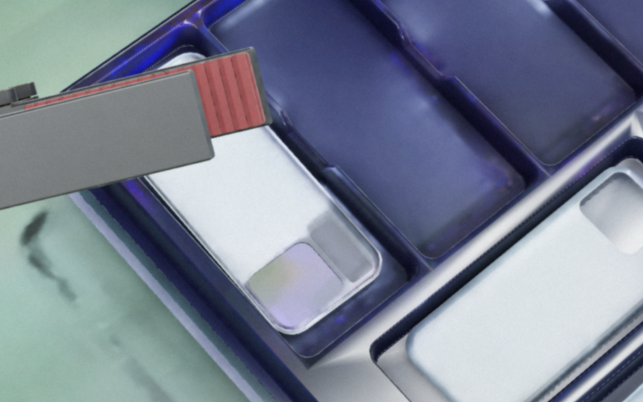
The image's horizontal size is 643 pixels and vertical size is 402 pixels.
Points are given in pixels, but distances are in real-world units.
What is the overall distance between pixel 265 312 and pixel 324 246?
40 millimetres

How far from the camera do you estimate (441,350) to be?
76.4 cm

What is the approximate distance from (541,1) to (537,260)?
0.129 m

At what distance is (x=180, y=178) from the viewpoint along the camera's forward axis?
794mm

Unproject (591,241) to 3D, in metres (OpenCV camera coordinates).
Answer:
(0.111, 0.017, 0.790)

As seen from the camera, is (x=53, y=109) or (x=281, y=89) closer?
(x=53, y=109)

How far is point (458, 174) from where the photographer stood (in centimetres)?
80.6

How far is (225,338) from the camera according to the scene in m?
0.767

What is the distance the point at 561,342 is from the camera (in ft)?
2.523

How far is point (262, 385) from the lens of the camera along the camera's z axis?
2.547 feet

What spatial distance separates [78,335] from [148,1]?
0.545ft

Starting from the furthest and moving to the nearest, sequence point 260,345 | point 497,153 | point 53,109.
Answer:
point 497,153
point 260,345
point 53,109

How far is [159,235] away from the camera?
77.4cm

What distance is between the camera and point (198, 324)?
2.580 feet

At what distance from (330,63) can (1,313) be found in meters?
0.176

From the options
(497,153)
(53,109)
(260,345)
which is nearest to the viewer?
(53,109)

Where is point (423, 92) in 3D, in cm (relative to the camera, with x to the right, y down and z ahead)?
(4.4, -4.7, 82.2)

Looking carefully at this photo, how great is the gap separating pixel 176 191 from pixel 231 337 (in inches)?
2.67

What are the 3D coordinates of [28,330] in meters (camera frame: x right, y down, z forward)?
(-0.123, 0.054, 0.801)

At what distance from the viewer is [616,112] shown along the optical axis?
82.4 centimetres

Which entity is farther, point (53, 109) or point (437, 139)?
point (437, 139)

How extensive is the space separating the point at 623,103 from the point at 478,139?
6.7 centimetres

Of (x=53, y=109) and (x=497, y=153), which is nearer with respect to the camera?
(x=53, y=109)
